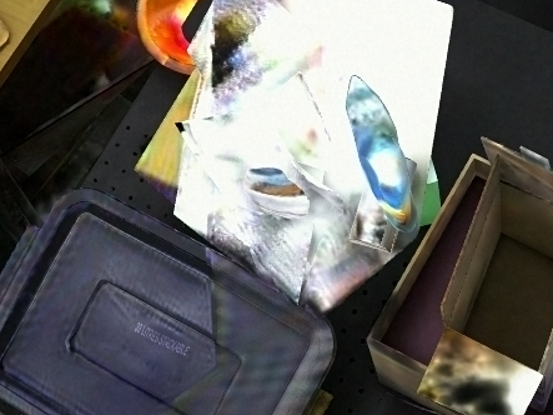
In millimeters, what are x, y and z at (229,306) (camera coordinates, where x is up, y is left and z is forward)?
(-109, 52, 1855)

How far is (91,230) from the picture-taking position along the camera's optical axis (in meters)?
1.90

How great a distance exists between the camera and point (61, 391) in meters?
1.89

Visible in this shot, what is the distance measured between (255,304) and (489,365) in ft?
1.06

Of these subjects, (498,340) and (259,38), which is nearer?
(498,340)

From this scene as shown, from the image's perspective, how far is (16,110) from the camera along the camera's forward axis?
2834 millimetres

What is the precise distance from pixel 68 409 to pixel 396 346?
0.38 metres

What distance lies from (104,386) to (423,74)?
496mm

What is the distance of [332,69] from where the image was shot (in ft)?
6.30

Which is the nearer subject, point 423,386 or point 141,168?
point 423,386

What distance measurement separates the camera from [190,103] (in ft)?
6.36

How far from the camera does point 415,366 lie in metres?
1.72

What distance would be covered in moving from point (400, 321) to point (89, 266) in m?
0.36

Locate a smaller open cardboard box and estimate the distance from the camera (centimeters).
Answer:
(526,241), 178.3 centimeters

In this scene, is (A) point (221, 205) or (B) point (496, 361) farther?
(A) point (221, 205)

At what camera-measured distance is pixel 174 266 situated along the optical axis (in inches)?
73.75

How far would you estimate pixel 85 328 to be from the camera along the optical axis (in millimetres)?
1899

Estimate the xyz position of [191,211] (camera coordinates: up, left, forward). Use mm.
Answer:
(-5, 94, 1871)
